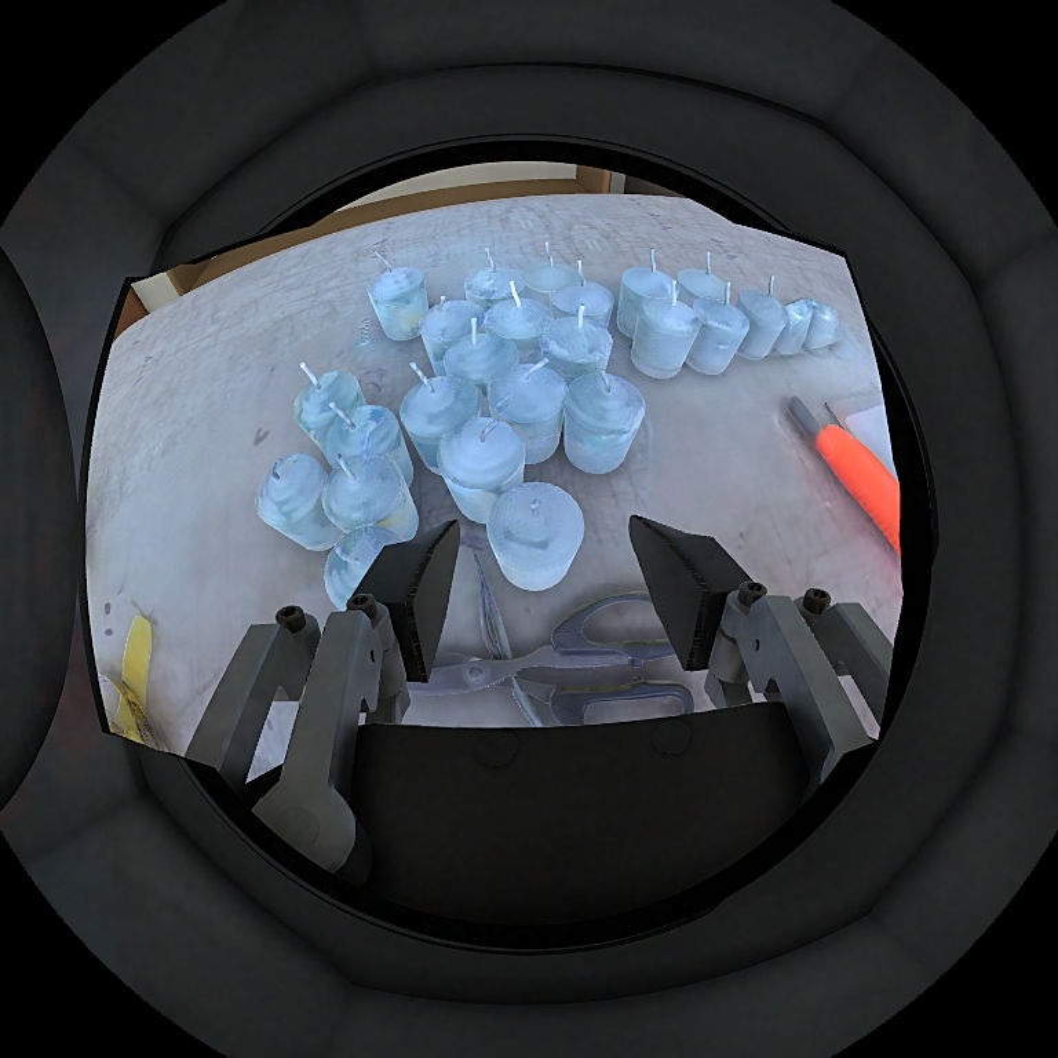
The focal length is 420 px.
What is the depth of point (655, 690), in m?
0.17
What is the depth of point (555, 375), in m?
0.19
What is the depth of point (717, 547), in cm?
9.2
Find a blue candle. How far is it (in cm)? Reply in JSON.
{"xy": [533, 539], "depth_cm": 15.5}
